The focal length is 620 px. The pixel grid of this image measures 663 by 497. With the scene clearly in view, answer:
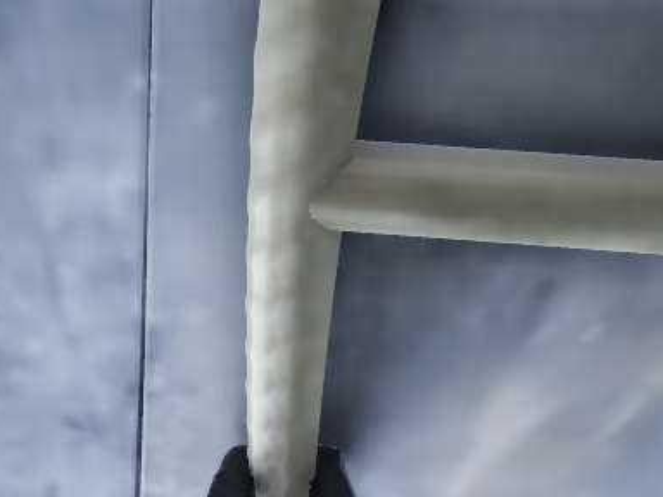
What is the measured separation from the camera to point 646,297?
0.086 m

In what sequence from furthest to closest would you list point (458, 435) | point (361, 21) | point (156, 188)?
1. point (458, 435)
2. point (156, 188)
3. point (361, 21)

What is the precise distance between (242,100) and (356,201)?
0.020m

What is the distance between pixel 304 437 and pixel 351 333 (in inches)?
0.65

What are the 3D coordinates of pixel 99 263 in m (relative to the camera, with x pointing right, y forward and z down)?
(-0.034, 0.089, 0.002)

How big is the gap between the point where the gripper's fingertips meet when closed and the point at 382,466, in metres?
0.018

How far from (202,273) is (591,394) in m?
0.062

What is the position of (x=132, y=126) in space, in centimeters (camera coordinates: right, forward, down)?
(-2.5, 7.6, -1.5)

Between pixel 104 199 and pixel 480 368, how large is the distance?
0.199ft

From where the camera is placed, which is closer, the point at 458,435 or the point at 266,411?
the point at 266,411

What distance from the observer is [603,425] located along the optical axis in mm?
102

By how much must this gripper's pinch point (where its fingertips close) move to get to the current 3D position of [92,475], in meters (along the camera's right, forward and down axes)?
(-0.039, 0.012, 0.006)

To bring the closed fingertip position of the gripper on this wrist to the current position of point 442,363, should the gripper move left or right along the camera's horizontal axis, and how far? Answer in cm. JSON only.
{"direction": "right", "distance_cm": 2.5}

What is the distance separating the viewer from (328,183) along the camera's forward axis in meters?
0.063

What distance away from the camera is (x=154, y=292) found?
90 mm

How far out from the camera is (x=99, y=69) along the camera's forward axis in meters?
0.072

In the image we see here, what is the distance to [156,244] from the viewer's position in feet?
0.278

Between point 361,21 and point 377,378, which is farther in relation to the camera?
point 377,378

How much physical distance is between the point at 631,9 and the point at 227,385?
0.250ft

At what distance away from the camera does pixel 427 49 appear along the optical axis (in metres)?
0.068

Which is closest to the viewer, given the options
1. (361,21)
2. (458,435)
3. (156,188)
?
(361,21)

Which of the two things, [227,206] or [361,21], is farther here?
[227,206]

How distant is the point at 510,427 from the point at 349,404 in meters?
0.027

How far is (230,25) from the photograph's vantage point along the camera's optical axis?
0.067 m

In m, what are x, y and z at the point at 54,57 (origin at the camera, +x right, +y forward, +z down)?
(-0.033, 0.071, -0.023)

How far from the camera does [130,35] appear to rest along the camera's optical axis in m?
0.069
